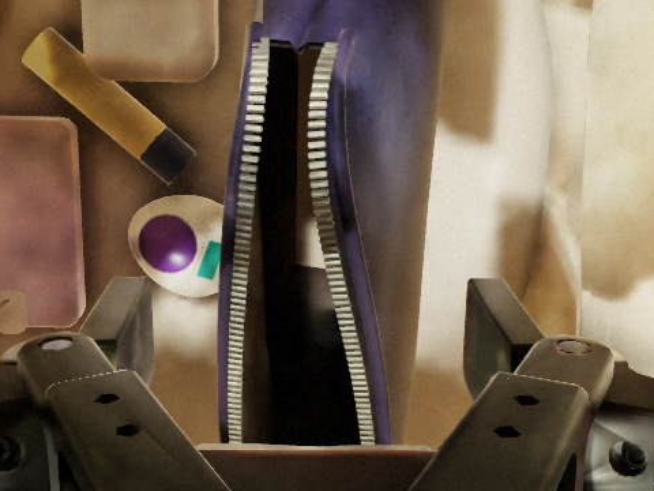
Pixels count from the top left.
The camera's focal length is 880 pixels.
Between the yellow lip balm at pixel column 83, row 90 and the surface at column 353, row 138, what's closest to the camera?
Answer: The surface at column 353, row 138
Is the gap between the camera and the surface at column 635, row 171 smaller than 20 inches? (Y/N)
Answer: Y
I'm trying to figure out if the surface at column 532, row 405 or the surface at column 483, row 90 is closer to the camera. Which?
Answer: The surface at column 532, row 405
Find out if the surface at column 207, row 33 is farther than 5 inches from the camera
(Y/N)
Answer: Y
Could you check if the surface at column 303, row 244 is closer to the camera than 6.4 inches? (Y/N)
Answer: N
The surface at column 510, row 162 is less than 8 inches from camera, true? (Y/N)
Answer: N
